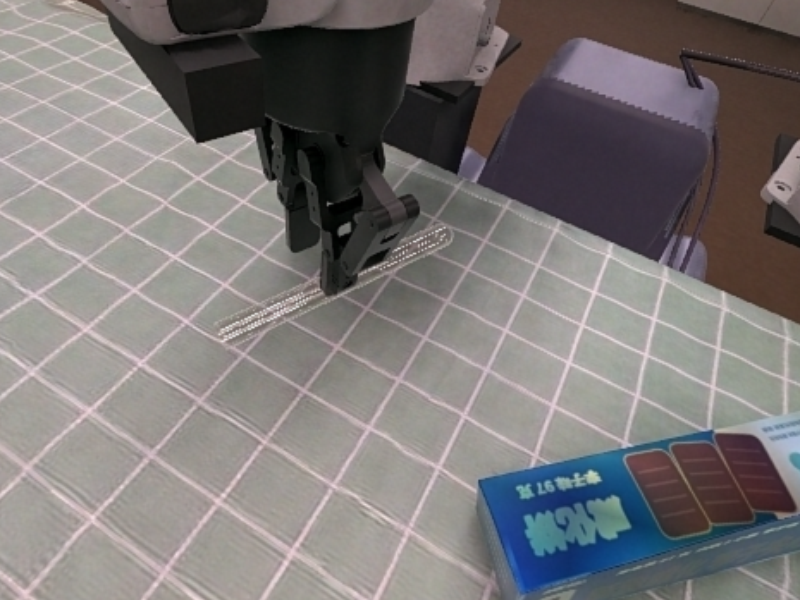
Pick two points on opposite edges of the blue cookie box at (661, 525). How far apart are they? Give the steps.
Real span ~ 7.1 cm
Opposite edges: (644, 443), (674, 584)
Span in pixels = sqrt((674 - 644)**2 + (584 - 443)**2) = 144 px
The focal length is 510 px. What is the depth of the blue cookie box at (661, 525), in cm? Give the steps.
Depth = focal length * real span / span in pixels = 510 * 7.1 / 144 = 25.1 cm
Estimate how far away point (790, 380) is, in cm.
36.8
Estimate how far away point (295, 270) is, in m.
0.384
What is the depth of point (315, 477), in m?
0.285
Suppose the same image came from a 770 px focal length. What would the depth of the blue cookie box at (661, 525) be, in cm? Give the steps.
Depth = focal length * real span / span in pixels = 770 * 7.1 / 144 = 38.0 cm
